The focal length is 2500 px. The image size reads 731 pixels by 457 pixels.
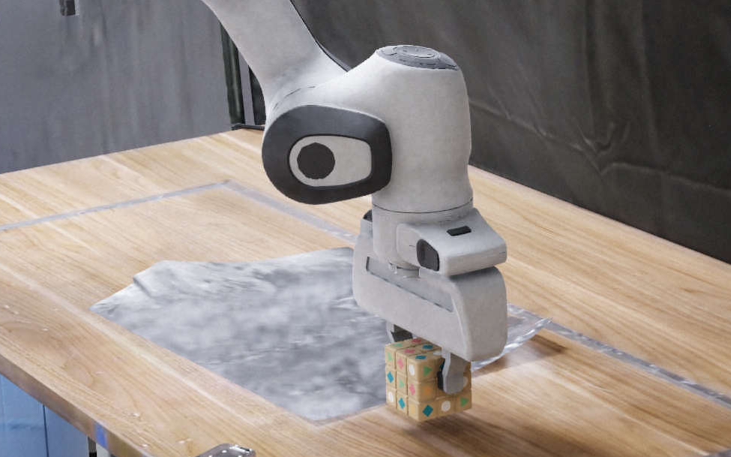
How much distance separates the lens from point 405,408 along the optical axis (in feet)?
7.239

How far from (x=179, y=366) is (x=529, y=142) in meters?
0.684

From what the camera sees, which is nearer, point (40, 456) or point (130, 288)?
point (130, 288)

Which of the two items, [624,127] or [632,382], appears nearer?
[632,382]

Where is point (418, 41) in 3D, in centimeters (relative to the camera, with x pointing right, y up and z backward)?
(6.7, 23.4, -313.4)

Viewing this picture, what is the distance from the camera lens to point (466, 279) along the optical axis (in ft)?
6.920

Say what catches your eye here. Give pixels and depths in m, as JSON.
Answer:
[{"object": "shiny silver sheet", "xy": [256, 323], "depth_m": 2.519}]

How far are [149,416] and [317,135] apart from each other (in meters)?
0.352

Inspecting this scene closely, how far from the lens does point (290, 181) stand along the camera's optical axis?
2.116 m

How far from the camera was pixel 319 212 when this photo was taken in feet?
9.477

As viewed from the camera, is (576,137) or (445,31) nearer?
(576,137)

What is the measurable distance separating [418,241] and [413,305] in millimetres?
84

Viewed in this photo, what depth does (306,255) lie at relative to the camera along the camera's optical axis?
268.9 centimetres

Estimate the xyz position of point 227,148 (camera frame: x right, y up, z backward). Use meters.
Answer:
(-0.175, 0.101, -3.177)

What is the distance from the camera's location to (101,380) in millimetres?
2387

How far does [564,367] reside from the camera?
2.365 m

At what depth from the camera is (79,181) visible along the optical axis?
3059 millimetres

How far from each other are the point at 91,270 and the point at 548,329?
1.776 ft
